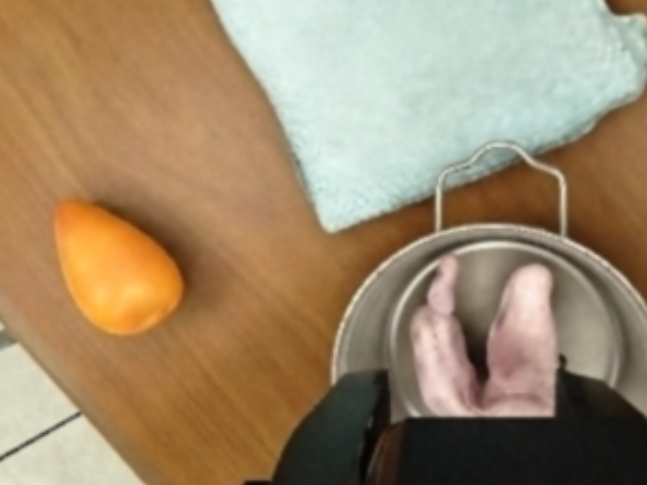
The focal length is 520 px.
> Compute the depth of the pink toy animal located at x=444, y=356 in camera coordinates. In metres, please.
0.166 m.
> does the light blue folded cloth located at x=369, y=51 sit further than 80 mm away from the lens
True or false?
True.
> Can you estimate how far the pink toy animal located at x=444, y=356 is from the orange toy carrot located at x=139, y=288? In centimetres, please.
10.3 cm.
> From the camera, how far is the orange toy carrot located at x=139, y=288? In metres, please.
0.192 m.
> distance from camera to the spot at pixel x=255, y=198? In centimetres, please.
20.2 cm.
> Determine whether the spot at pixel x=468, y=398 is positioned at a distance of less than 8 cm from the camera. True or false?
False.
